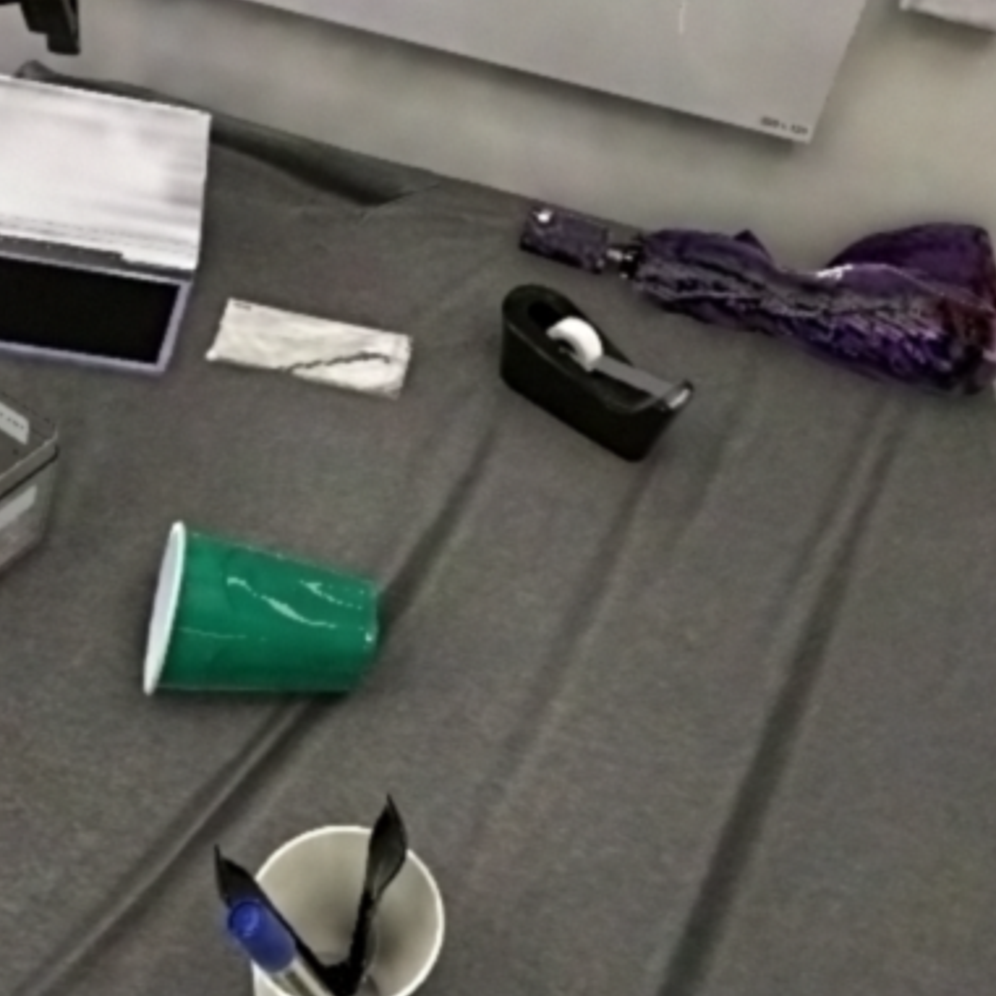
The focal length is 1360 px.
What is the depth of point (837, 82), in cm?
108.7
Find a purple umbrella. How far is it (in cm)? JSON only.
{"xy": [874, 307], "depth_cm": 108.7}
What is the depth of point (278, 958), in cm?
56.2
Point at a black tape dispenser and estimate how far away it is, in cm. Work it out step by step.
Location: (628, 430)
Edge pixels: (502, 317), (666, 431)
Apparent size = √((666 − 502)² + (431 − 317)²) = 200 px
True size ≈ 14.7 cm
Depth = focal length × true size ÷ apparent size = 1360 × 14.7 ÷ 200 = 100.0 cm
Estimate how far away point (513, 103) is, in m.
1.14
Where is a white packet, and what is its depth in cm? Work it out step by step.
Location: (375, 354)
Edge pixels: (219, 329), (405, 368)
Apparent size = √((405 − 219)² + (368 − 329)²) = 190 px
True size ≈ 13.9 cm
Depth = focal length × true size ÷ apparent size = 1360 × 13.9 ÷ 190 = 99.5 cm
